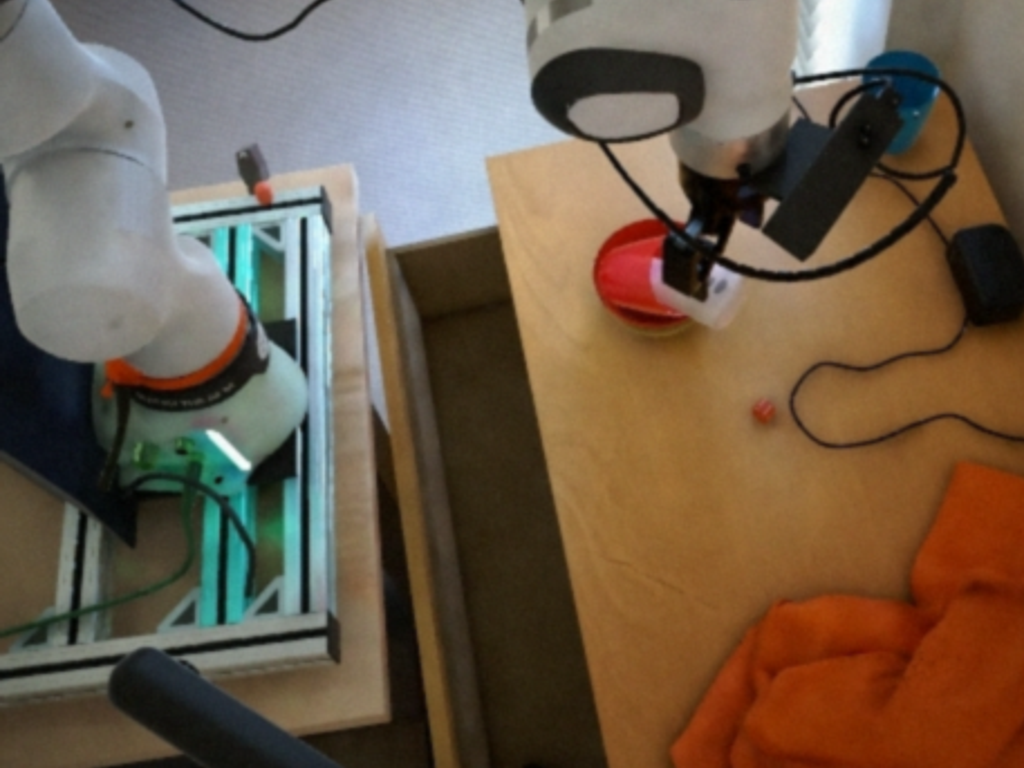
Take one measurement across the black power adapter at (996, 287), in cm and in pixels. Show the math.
Actual size: about 9.7 cm
Endpoints: (973, 226), (1009, 322)
Size in the image = sqrt((1009 - 973)^2 + (322 - 226)^2) = 103 px
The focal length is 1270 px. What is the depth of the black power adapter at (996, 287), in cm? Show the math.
Distance = focal length * actual size / size in the image = 1270 * 9.7 / 103 = 119.6 cm
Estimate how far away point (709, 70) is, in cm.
81.0
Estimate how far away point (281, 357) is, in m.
1.187
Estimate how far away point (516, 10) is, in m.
2.510
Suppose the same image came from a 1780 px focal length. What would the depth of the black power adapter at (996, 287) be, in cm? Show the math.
Distance = focal length * actual size / size in the image = 1780 * 9.7 / 103 = 167.6 cm
